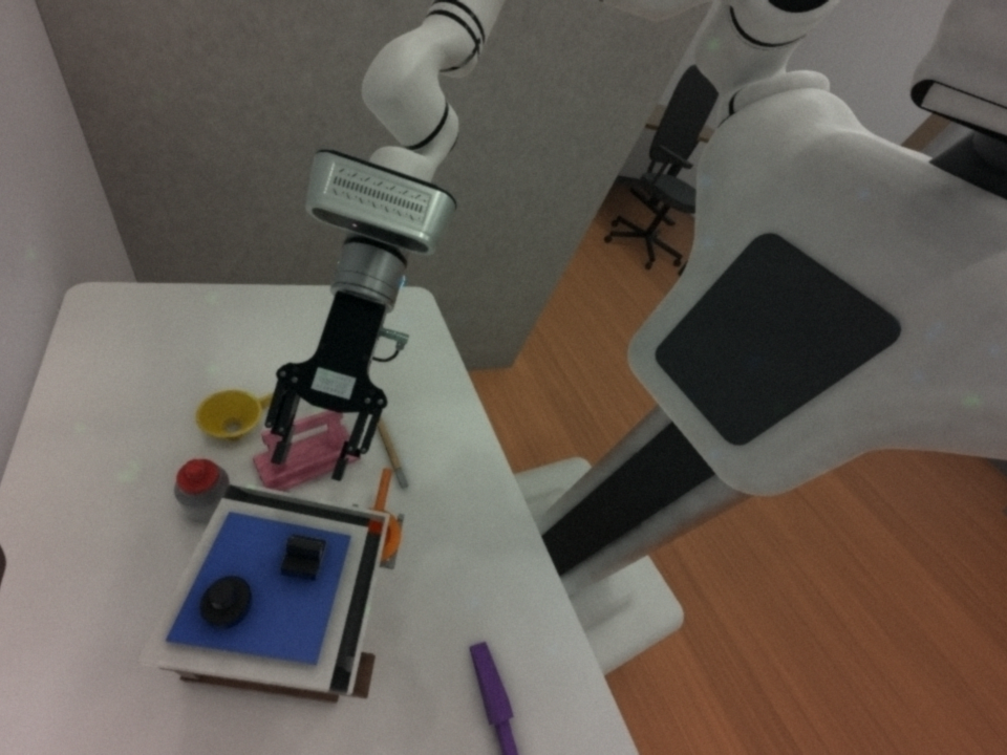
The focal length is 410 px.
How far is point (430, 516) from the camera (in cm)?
54.6
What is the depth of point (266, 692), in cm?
37.6
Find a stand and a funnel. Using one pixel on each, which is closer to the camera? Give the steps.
Stand: pixel (255, 674), depth ≈ 28.8 cm
Funnel: pixel (221, 415), depth ≈ 53.3 cm
Depths: 28.8 < 53.3
Answer: stand
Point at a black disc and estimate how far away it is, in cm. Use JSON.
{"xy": [231, 599], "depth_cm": 27.8}
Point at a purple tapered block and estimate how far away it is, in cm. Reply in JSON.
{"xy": [488, 685], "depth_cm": 42.6}
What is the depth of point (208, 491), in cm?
43.3
